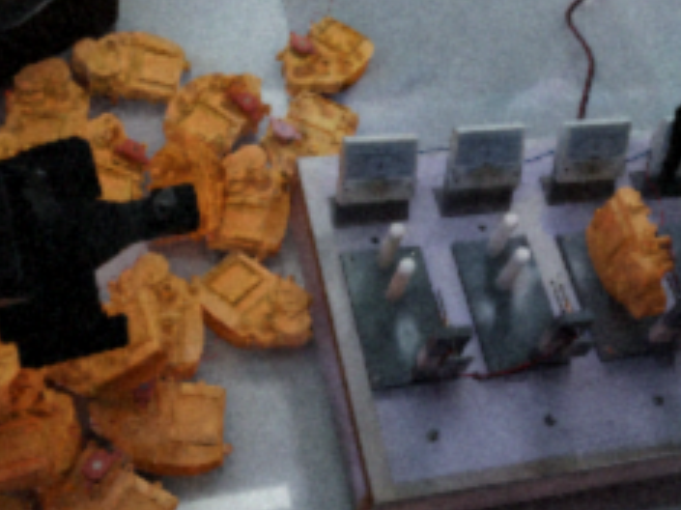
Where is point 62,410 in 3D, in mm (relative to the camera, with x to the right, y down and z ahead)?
(-203, 113, 712)

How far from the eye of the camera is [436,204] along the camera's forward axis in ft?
2.780

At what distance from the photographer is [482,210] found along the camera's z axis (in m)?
0.848

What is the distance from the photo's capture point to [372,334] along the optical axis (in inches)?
29.97

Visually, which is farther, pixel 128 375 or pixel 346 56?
pixel 346 56

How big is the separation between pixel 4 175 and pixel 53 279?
7.3 cm

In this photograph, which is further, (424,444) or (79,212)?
(424,444)

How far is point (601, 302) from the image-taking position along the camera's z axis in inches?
32.13

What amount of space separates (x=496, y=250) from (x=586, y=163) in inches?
4.63

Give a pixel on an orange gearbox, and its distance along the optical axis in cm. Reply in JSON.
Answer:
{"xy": [256, 317], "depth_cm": 80.8}

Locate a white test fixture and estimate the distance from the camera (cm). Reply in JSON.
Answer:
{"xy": [381, 299], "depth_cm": 77.9}

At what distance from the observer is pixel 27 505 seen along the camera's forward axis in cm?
71.0

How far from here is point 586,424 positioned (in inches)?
30.06

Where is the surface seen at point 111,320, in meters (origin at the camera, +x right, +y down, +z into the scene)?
(-0.140, 0.040, 0.593)

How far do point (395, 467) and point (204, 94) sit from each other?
40.9 centimetres

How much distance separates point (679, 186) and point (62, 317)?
1.418 feet

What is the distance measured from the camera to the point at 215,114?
35.92 inches

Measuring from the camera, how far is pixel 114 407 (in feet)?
2.467

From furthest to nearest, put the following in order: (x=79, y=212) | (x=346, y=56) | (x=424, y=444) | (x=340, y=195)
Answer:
(x=346, y=56)
(x=340, y=195)
(x=424, y=444)
(x=79, y=212)
